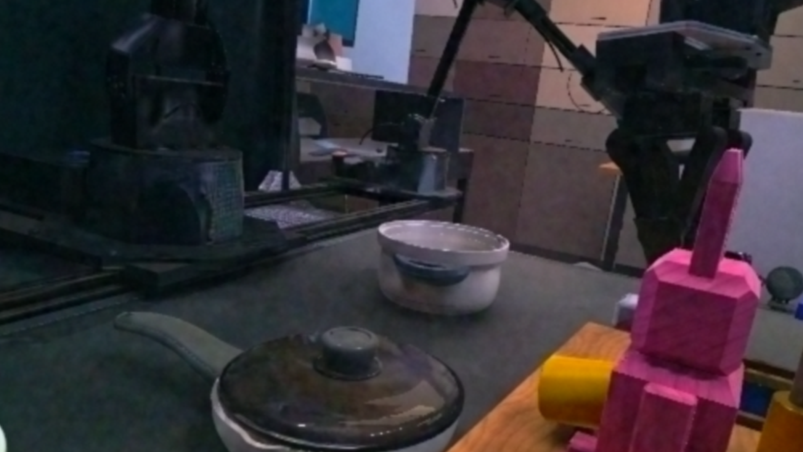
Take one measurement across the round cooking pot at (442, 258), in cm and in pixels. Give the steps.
Physical size ≈ 10.4 cm
Opposite edges: (379, 261), (500, 274)
Size in the image = sqrt((500 - 379)^2 + (274 - 261)^2) = 122 px
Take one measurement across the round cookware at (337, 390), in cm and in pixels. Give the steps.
Physical size ≈ 11.2 cm
Opposite edges: (216, 390), (463, 390)
Size in the image = 463 - 216 = 247 px
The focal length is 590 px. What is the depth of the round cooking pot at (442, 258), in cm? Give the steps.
Depth = focal length * physical size / size in the image = 590 * 10.4 / 122 = 50.3 cm
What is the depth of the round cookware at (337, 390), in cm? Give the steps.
Depth = focal length * physical size / size in the image = 590 * 11.2 / 247 = 26.8 cm
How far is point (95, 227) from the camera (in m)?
0.495
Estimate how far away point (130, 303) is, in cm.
44.5
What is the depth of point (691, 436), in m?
0.166
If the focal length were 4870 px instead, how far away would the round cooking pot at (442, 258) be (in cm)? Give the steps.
Depth = focal length * physical size / size in the image = 4870 * 10.4 / 122 = 415.1 cm
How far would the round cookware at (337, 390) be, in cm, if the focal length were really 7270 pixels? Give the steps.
Depth = focal length * physical size / size in the image = 7270 * 11.2 / 247 = 329.7 cm
